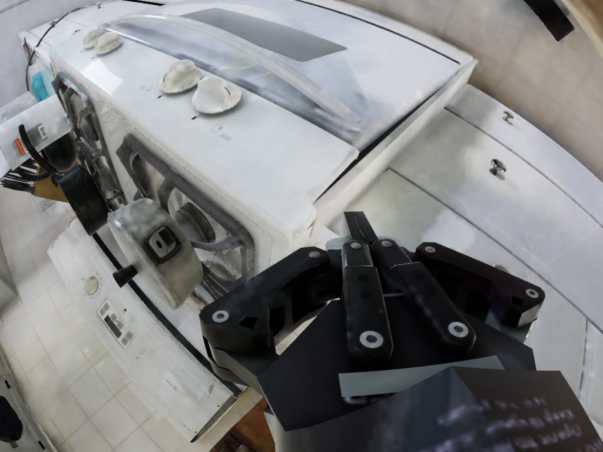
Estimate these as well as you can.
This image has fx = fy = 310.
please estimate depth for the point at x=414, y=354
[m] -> About 0.075 m.
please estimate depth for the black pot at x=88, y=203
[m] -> About 0.613 m.
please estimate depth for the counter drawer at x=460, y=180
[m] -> About 0.405 m.
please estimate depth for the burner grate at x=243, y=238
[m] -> About 0.302 m.
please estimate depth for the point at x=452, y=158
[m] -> About 0.438 m.
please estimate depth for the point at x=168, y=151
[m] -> About 0.303 m.
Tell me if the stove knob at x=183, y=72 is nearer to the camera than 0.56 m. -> Yes.
